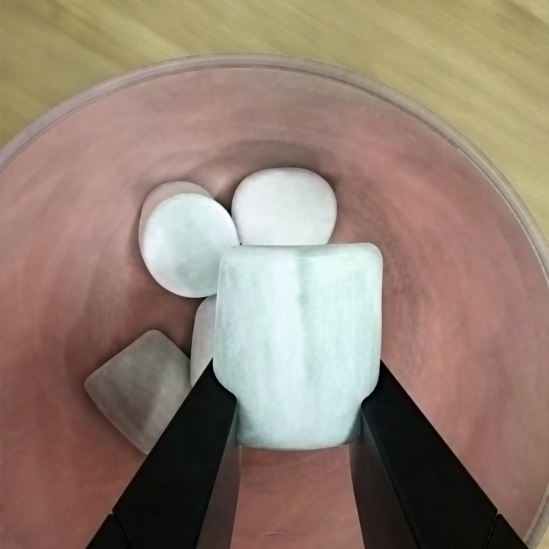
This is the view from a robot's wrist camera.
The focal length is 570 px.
Question: What is the range offset of the point at x=483, y=31 behind the marshmallow @ x=272, y=333? Measure in inches.
Answer: Around 4.2 inches.

Question: I need to know which is nearer the camera, the point at x=118, y=188 or the point at x=360, y=312.
Answer: The point at x=360, y=312.

Question: Tell me the distance from the viewpoint to the point at x=393, y=410. Measure in inches.
Answer: Around 3.1 inches.

Question: What depth does the camera see the point at x=428, y=285 at? Measure in inches.
Answer: Around 6.9 inches.

